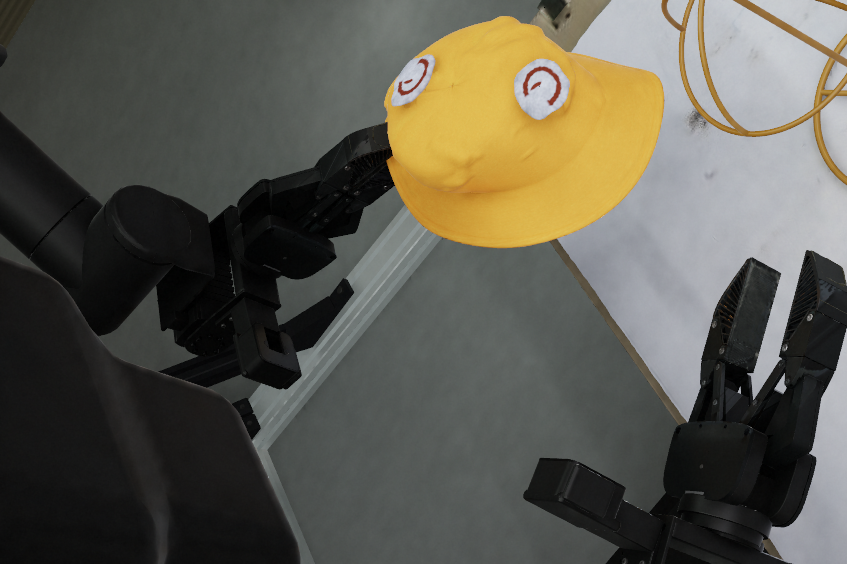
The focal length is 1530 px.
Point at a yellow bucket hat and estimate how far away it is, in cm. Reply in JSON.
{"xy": [538, 132], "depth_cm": 109.6}
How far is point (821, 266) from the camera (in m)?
0.93
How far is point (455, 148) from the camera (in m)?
1.10
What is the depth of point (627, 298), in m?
1.31
